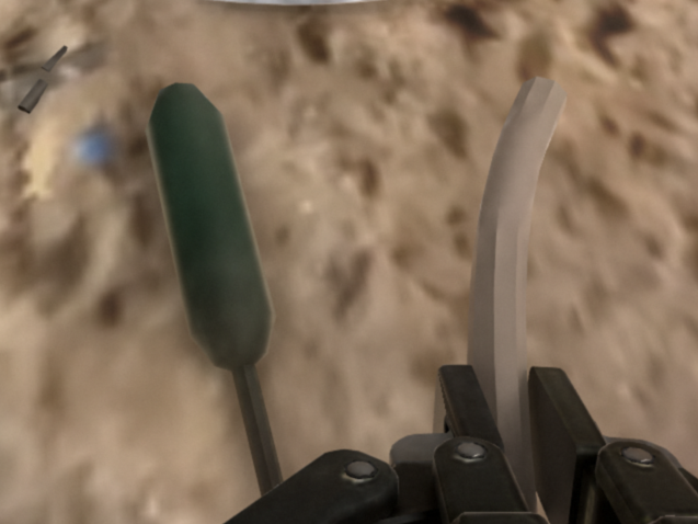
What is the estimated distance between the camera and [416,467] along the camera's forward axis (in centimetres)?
12.6

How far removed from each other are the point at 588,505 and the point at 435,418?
0.043 meters

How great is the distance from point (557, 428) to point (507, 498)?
0.038 m

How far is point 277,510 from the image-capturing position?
0.103 metres

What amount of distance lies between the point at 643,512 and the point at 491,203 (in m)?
0.091

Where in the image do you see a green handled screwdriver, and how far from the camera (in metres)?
[204,236], 0.220 metres

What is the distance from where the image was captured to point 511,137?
0.620 feet

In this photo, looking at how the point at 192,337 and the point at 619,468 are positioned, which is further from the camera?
the point at 192,337

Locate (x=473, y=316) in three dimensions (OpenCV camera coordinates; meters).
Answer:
(0.028, 0.012, 0.168)

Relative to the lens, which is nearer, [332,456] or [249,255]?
[332,456]

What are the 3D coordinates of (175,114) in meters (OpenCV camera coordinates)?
(-0.054, -0.046, 0.235)

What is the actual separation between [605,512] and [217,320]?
12.3 centimetres

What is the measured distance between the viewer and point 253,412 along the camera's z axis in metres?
0.210

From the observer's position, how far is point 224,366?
217 millimetres

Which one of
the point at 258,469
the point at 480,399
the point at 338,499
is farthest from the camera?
the point at 258,469

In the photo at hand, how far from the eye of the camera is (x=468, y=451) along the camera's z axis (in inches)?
4.68

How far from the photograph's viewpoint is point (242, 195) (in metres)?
0.238

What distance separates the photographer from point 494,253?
0.566 ft
